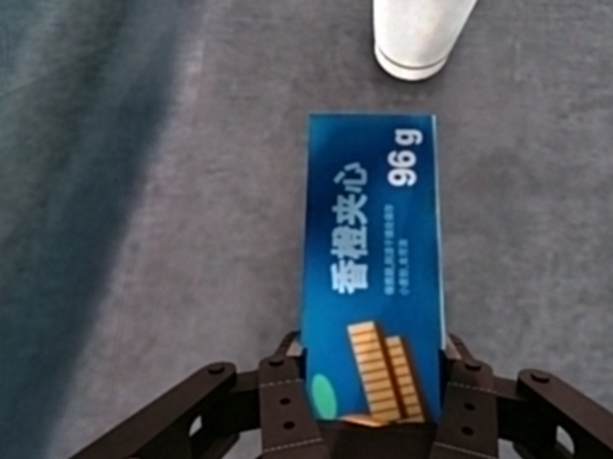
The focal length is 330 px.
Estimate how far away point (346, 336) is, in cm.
12.4
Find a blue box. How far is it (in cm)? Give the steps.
Pixel: (354, 200)
Endpoints: (303, 269), (441, 269)
Apparent size = 441 - 303 = 138 px
Real size ~ 5.3 cm
Depth = focal length * real size / apparent size = 330 * 5.3 / 138 = 12.7 cm
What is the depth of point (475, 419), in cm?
7.4
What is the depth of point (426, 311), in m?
0.125
